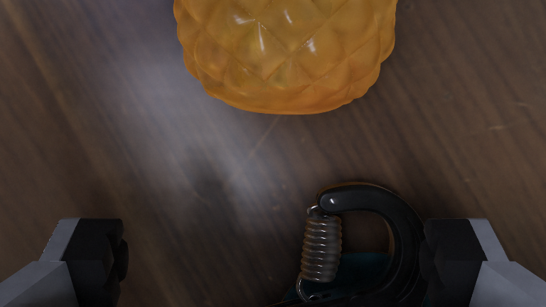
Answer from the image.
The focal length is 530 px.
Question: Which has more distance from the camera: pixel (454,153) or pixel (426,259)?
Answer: pixel (454,153)

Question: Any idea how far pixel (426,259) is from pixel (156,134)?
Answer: 15.1 centimetres

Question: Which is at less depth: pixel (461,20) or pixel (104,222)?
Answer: pixel (104,222)

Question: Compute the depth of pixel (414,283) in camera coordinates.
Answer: 23.0 centimetres

